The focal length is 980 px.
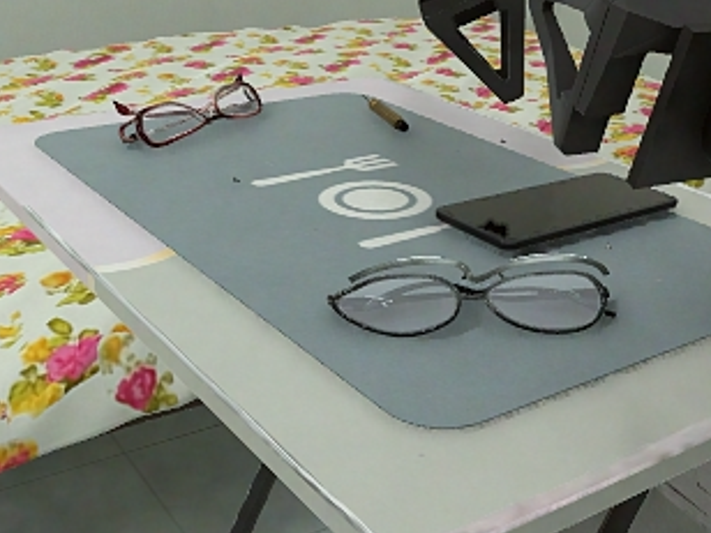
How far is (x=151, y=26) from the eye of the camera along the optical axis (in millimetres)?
2521

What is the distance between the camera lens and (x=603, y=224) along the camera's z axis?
1.959 ft

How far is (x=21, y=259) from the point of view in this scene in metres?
1.097

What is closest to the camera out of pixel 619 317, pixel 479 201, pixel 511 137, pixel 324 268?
pixel 619 317

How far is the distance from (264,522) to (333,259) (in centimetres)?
80.2

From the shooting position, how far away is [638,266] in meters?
0.553

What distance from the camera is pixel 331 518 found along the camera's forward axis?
0.360 metres

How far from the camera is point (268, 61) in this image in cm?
184.2

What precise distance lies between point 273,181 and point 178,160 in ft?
0.261

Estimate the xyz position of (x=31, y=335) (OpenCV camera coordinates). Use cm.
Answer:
(-29.3, 6.6, 94.9)

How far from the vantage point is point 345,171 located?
70.5 centimetres

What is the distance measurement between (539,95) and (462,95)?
0.420 ft

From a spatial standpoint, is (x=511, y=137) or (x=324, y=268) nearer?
(x=324, y=268)

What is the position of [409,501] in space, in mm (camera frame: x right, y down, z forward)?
(20, 87, 356)

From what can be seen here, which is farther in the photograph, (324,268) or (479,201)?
(479,201)

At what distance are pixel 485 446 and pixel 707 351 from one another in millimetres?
144

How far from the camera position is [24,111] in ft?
5.215
